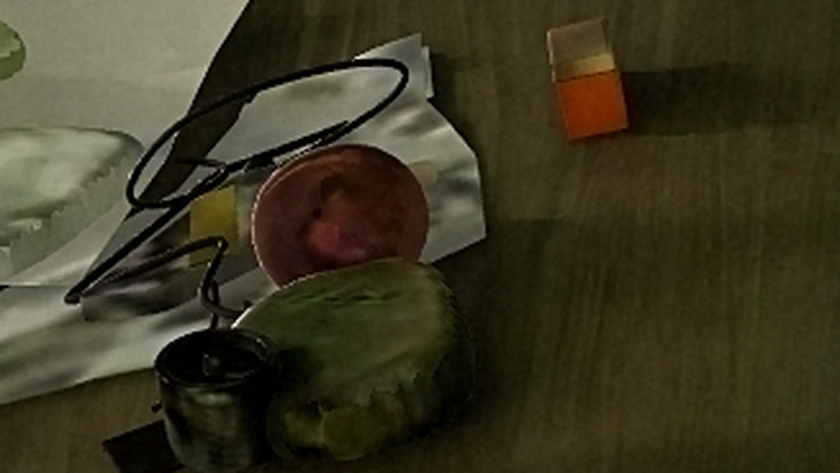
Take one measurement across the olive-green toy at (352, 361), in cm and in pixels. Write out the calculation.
Real size ≈ 9.3 cm
Opposite edges: (277, 384), (469, 328)
Size in pixels = √((469 - 277)² + (384 - 328)²) = 200 px
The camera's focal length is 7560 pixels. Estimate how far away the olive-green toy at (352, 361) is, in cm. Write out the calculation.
Depth = focal length × real size / size in pixels = 7560 × 9.3 / 200 = 351.5 cm
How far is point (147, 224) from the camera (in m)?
3.639
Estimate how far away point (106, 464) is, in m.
3.459
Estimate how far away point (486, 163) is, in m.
3.617
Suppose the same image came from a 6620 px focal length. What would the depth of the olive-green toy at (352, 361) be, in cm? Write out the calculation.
Depth = focal length × real size / size in pixels = 6620 × 9.3 / 200 = 307.8 cm
